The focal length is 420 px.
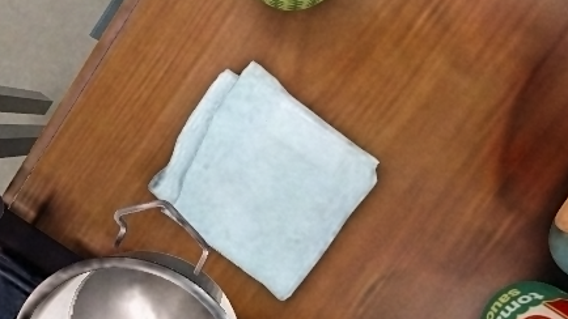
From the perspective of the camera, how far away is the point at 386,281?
26.6 centimetres

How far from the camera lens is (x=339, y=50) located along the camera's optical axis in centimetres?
25.5

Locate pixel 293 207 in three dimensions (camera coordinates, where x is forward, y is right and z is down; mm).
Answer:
(254, 5, 29)

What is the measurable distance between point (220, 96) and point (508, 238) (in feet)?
0.644

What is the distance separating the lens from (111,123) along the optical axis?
255 mm

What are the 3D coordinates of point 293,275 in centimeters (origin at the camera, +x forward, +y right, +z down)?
(25.6, 0.5, 7.1)

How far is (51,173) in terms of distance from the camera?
0.256m

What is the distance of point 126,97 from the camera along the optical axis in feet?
0.832

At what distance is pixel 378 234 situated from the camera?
0.865ft

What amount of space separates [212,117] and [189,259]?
0.092 meters

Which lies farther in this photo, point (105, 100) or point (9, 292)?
point (105, 100)

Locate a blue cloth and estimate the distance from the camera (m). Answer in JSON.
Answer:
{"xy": [272, 196], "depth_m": 0.253}

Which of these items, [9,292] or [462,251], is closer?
[9,292]

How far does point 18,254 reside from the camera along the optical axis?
223 millimetres

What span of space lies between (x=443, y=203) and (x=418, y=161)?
0.099ft

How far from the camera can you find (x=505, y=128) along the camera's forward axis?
0.261m

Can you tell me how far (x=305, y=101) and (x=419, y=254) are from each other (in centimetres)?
11.8
